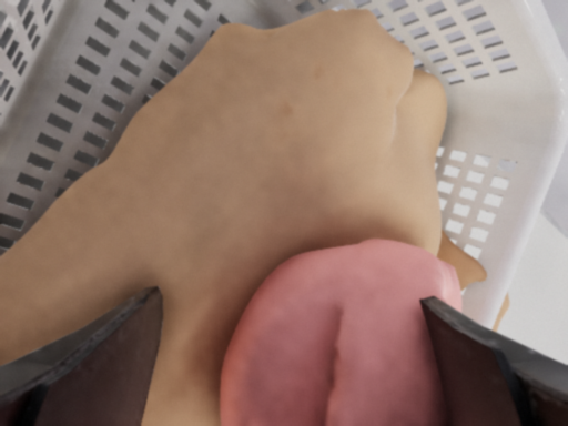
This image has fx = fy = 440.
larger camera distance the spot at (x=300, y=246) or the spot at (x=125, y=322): The spot at (x=300, y=246).
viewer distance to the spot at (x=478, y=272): 238mm.
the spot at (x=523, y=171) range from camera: 244mm.
